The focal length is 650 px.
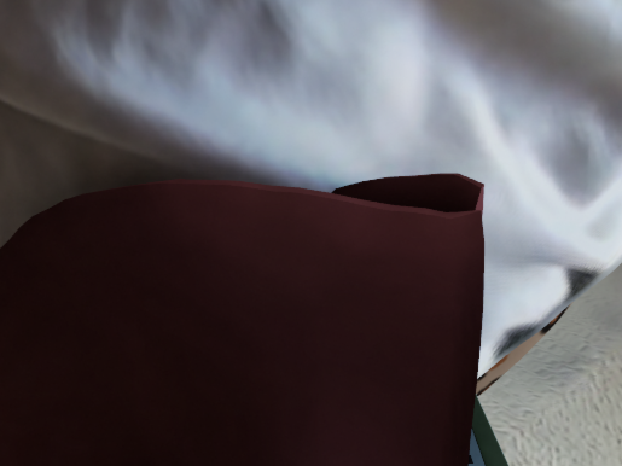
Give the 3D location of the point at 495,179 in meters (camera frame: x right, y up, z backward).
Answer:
(0.042, 0.012, -0.152)

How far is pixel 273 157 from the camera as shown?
13.3 centimetres

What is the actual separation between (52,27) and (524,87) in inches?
4.22

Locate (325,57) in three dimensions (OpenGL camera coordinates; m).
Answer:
(0.003, 0.037, -0.134)

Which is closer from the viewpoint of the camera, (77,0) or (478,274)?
(478,274)

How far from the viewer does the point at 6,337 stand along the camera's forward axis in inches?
4.53

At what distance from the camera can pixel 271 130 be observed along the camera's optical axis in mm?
133

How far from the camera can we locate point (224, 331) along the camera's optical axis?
4.01 inches

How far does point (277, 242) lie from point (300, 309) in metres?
0.011

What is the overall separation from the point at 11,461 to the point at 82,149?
0.206 feet

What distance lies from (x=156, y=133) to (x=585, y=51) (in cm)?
10.2

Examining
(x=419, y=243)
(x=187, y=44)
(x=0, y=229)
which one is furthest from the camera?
(x=0, y=229)

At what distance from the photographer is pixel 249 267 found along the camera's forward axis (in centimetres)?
10.2

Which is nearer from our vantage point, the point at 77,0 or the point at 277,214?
the point at 277,214

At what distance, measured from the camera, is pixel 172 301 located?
0.103m

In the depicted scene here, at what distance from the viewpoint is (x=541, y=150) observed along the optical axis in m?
0.158

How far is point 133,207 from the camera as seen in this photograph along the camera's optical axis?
4.24 inches

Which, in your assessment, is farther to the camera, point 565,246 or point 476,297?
point 565,246

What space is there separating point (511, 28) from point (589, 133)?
3.4 cm

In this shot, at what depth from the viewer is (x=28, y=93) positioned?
135 mm

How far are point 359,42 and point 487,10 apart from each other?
0.113ft

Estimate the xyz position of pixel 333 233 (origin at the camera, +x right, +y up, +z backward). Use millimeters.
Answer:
(4, 0, -104)

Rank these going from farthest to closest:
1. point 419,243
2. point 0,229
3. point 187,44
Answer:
point 0,229, point 187,44, point 419,243
